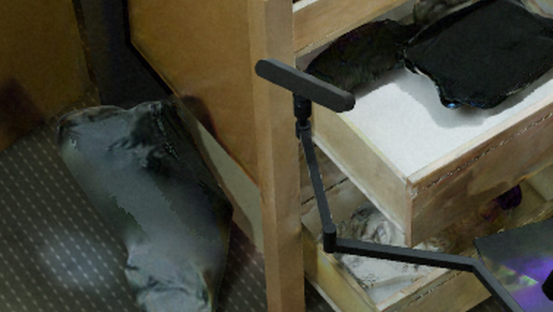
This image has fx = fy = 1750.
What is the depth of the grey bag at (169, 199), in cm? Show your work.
True size ≈ 26.5 cm
Edges: (113, 228), (214, 177)
Size in pixels = √((214 − 113)² + (228 − 177)²) = 113 px
Depth = focal length × true size ÷ size in pixels = 1750 × 26.5 ÷ 113 = 410.4 cm
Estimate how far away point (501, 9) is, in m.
3.689
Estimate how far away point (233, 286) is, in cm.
398.4
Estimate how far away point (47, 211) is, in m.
4.117
